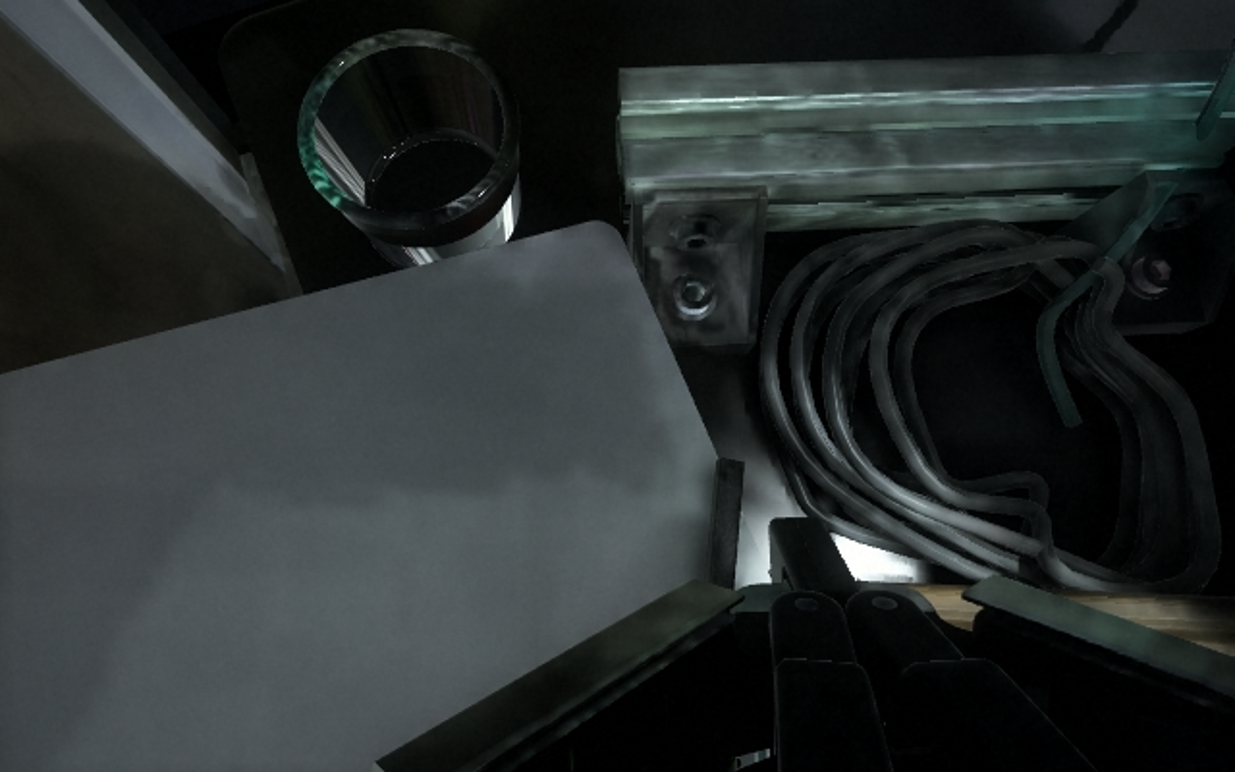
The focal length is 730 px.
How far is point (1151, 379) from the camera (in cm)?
23.1
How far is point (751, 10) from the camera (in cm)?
28.5
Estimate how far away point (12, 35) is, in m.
0.612
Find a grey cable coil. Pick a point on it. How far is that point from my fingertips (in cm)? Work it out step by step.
Where the fingertips would meet: pixel (794, 554), depth ≈ 16.6 cm
Grey cable coil: pixel (938, 535), depth ≈ 22.5 cm
Forward = object depth - fingertip depth = 22.5 - 16.6 = 5.9 cm
Right of the fingertips ≈ 5.9 cm
Down from the fingertips ≈ 0.8 cm
Straight-line distance = sqrt(forward^2 + right^2 + down^2) = sqrt(5.9^2 + 5.9^2 + 0.8^2) = 8.4 cm
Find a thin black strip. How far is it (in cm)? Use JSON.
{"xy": [728, 496], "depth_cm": 20.4}
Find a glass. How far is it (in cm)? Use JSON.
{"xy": [415, 197], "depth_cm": 25.6}
